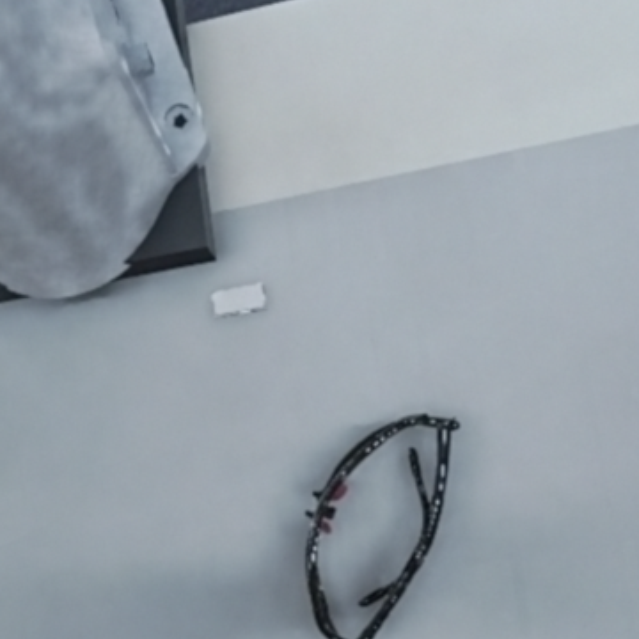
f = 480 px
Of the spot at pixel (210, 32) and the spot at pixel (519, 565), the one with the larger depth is the spot at pixel (210, 32).
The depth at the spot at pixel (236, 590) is 0.246 meters.
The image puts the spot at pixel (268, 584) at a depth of 0.247 meters.
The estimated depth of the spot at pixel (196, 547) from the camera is 0.252 meters.
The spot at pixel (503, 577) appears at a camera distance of 0.251 meters.
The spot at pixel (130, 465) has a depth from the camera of 0.264 meters.
